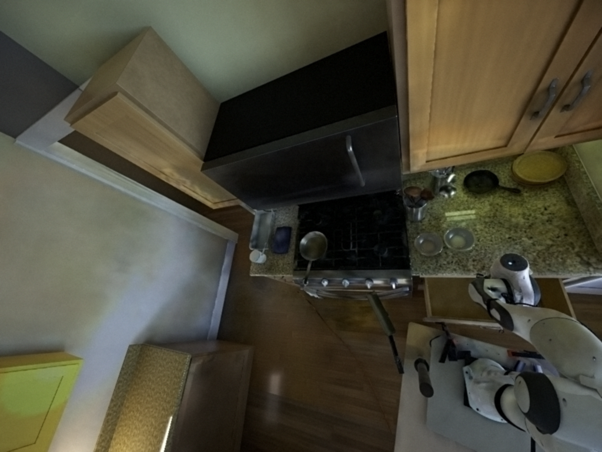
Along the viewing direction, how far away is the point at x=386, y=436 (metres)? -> 1.69
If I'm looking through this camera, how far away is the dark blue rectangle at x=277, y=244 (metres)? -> 1.68
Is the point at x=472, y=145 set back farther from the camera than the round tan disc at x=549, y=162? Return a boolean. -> false
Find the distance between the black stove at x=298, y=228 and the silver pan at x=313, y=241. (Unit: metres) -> 0.19
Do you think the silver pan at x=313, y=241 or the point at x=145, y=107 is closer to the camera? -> point at x=145, y=107
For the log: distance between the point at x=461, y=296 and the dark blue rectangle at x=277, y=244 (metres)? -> 1.32
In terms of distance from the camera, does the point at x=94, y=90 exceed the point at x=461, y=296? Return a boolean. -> false
